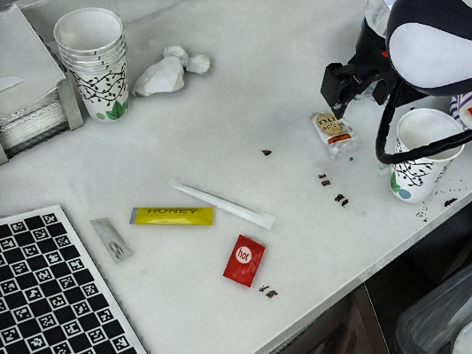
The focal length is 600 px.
Planning a pinch grasp: is the stacked paper cup at pixel 104,32 narrower than the 4 cm finger gap? Yes or no? No.
depth of the yellow packet at pixel 178,213 Approx. 79.6 cm.
Give me the range from the camera to the nut spread packet at pixel 342,137. Approx. 89.4 cm.
So how far away from us is the stacked paper cup at pixel 104,32 in this picture? Approx. 83.9 cm.
